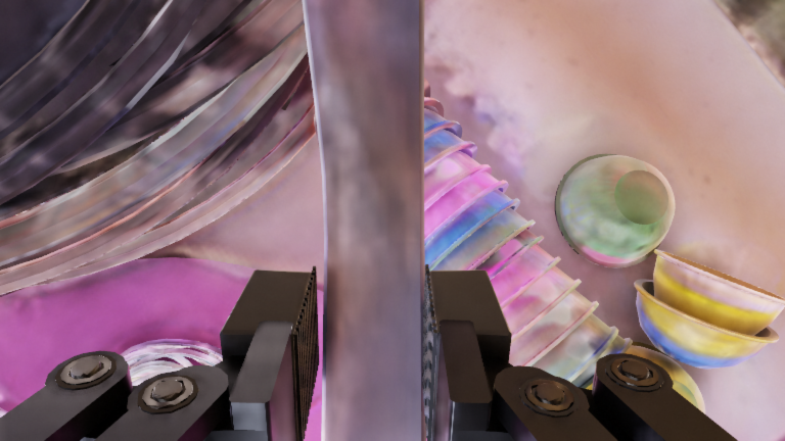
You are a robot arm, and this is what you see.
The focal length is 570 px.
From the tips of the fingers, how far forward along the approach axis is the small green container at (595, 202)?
176mm

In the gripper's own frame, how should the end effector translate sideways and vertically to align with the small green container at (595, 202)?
99mm right, 49mm down

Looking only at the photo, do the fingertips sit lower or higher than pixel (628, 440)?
higher

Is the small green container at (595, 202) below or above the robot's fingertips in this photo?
above

